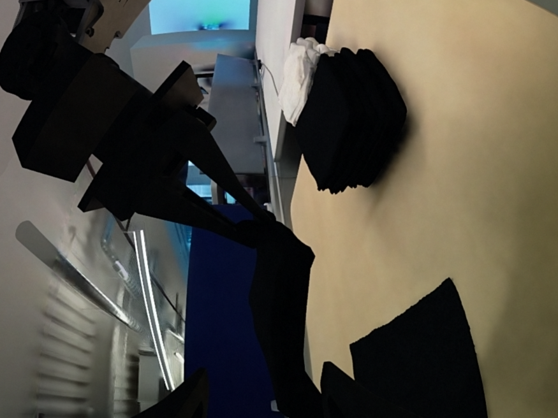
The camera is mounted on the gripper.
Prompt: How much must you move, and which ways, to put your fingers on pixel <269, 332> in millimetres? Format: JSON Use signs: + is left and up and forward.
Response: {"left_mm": -2, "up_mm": 19, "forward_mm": 7}

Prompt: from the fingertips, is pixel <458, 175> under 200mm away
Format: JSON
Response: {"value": false}

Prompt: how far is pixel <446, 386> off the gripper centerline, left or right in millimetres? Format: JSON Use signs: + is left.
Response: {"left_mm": -194}

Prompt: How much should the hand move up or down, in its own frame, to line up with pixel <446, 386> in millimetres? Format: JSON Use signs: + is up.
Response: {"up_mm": -130}

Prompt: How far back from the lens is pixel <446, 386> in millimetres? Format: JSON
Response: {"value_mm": 208}

